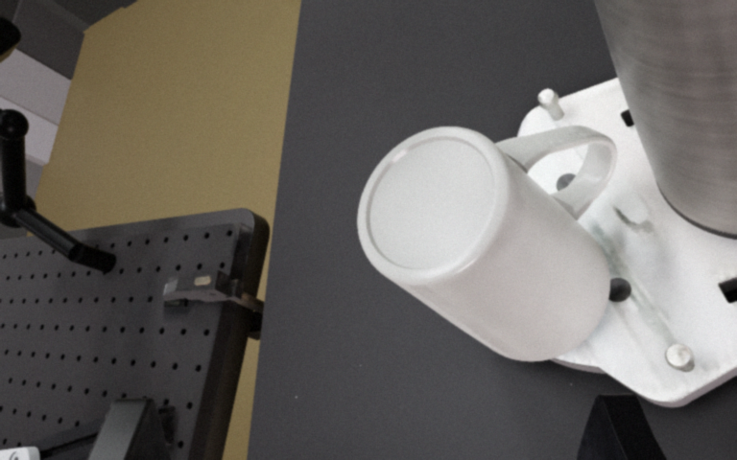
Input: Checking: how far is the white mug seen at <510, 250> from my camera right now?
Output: 0.225 metres
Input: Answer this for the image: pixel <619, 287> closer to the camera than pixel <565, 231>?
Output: no
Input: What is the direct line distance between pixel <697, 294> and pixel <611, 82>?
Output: 0.136 metres
